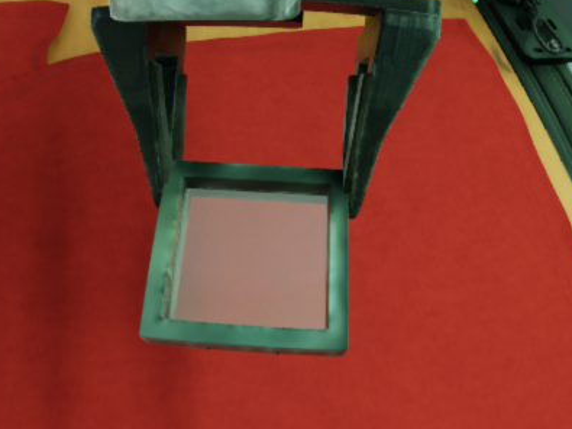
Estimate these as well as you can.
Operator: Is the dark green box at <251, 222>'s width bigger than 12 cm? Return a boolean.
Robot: False
